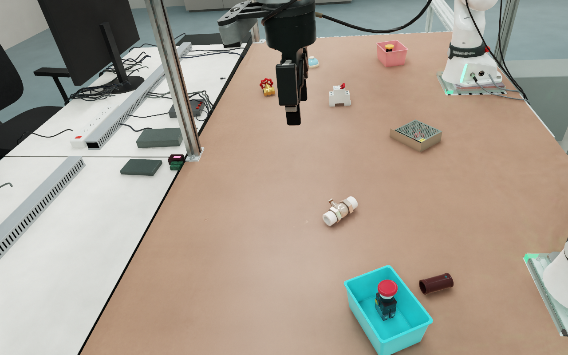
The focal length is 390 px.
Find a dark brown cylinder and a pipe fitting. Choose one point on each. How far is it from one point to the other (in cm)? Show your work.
Dark brown cylinder: pixel (442, 278), depth ≈ 82.5 cm
Pipe fitting: pixel (340, 213), depth ≈ 101.1 cm
Gap in the image plane ≈ 22.4 cm
Depth gap = 101.1 - 82.5 = 18.6 cm
Distance = sqrt(gap in the image plane^2 + depth gap^2) = sqrt(22.4^2 + 18.6^2) = 29.1 cm
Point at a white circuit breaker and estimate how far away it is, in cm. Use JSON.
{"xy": [339, 98], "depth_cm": 153.1}
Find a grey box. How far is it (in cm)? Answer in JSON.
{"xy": [151, 138], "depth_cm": 143.5}
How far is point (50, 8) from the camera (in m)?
1.467
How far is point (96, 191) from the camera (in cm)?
124.8
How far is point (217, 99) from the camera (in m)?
1.751
